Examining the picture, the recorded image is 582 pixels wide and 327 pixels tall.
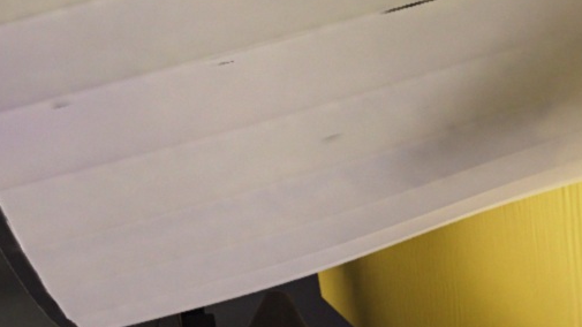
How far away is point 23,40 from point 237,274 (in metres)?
0.086

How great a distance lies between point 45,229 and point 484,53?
0.118 m

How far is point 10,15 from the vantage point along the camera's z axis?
0.102 metres

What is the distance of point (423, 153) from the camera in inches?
5.70

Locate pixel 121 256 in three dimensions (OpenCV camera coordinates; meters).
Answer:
(-0.043, 0.024, 0.128)

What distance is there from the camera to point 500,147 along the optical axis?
158 mm

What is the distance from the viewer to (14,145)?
107 mm

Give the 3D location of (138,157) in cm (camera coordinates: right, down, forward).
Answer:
(-3.4, -0.1, 11.4)

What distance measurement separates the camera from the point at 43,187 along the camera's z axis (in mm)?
111

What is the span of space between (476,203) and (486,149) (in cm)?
3.6

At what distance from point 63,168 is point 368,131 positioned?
0.243 feet

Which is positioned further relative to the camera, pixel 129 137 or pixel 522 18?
pixel 522 18

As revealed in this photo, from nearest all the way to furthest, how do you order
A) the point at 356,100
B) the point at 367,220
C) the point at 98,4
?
the point at 98,4 < the point at 356,100 < the point at 367,220

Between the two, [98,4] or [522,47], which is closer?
[98,4]

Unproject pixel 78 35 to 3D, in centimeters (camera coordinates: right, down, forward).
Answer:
(-4.5, -2.7, 10.5)

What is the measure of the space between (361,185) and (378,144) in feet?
0.046

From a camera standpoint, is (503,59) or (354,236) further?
(354,236)

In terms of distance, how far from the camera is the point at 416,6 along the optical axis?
12.4 cm

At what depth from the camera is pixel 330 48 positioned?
0.120m

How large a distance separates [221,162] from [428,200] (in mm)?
74

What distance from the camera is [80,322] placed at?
0.149 m

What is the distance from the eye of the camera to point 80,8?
0.341 ft

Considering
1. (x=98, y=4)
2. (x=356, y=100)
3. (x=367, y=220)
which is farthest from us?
(x=367, y=220)
